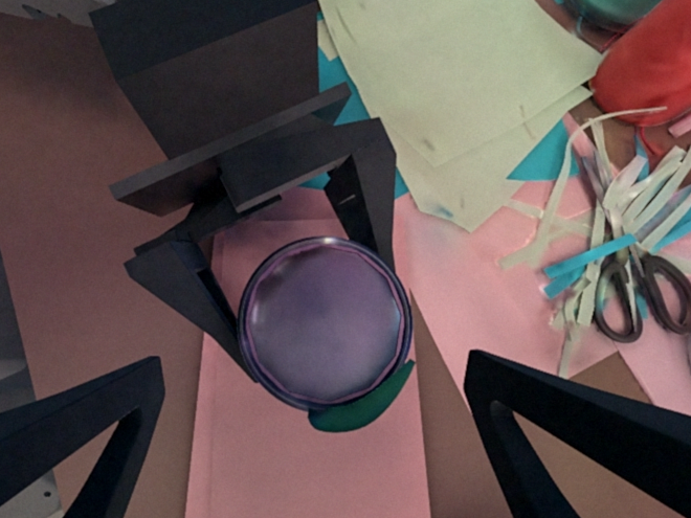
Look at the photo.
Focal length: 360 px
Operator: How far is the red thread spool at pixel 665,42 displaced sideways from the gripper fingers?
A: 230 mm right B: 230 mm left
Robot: A
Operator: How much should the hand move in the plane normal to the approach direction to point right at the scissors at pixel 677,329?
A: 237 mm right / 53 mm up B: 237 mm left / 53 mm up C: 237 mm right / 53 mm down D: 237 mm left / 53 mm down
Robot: C
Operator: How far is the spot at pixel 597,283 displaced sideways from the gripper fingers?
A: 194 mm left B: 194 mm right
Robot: B
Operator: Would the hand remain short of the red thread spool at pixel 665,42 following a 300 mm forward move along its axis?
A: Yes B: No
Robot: B
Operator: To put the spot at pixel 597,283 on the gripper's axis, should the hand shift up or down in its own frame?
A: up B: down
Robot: B
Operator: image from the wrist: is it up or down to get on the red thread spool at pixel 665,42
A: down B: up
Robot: B
